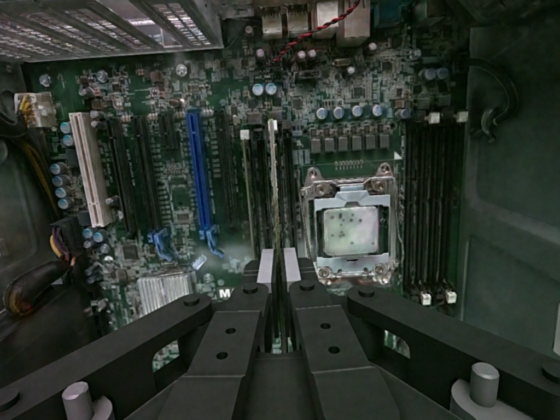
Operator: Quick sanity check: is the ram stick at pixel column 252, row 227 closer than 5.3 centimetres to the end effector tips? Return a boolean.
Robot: False
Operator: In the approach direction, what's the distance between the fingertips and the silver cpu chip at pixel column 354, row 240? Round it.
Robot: The silver cpu chip at pixel column 354, row 240 is 12 centimetres ahead.
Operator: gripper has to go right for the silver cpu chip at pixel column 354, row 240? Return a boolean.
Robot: True
